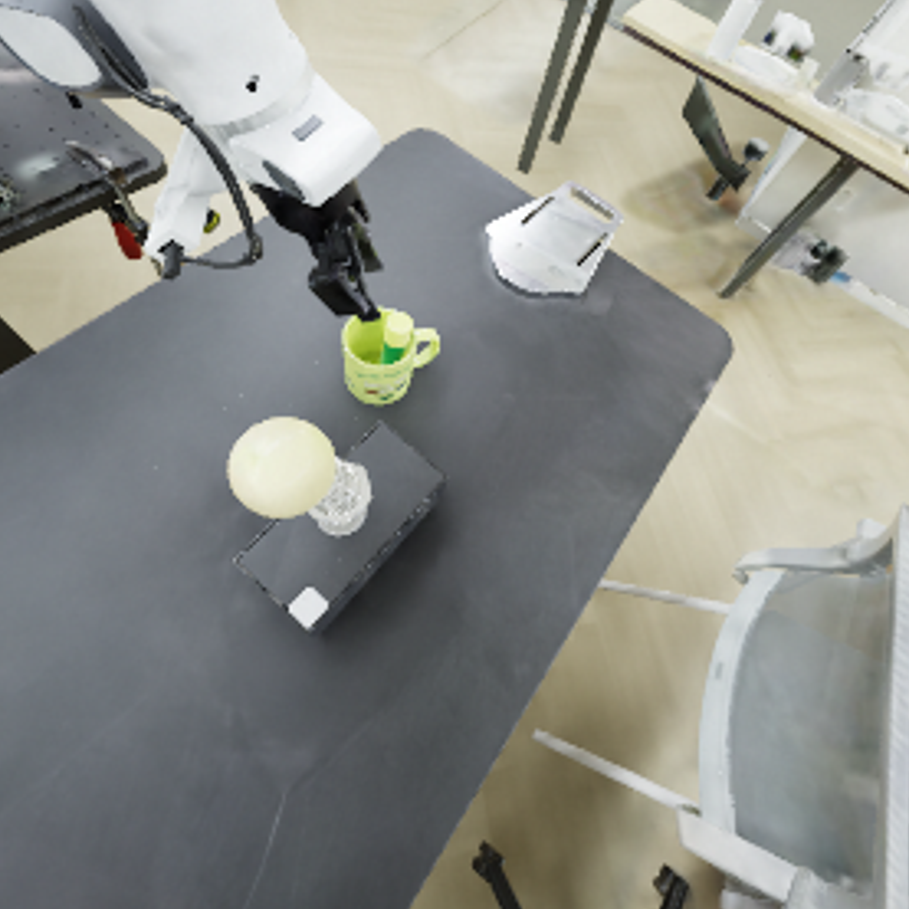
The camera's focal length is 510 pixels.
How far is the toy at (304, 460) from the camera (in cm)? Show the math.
Physical size ≈ 6.7 cm
Edges: (288, 518), (314, 426)
Size in pixels = sqrt((314 - 288)^2 + (518 - 426)^2) = 96 px
Depth = focal length * physical size / size in pixels = 510 * 6.7 / 96 = 35.6 cm
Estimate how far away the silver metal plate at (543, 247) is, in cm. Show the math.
Physical size ≈ 16.8 cm
Edges: (508, 216), (597, 267)
Size in pixels = sqrt((597 - 508)^2 + (267 - 216)^2) = 103 px
Depth = focal length * physical size / size in pixels = 510 * 16.8 / 103 = 83.2 cm
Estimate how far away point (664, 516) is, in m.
1.475
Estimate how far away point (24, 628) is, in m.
0.481
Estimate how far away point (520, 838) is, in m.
1.064
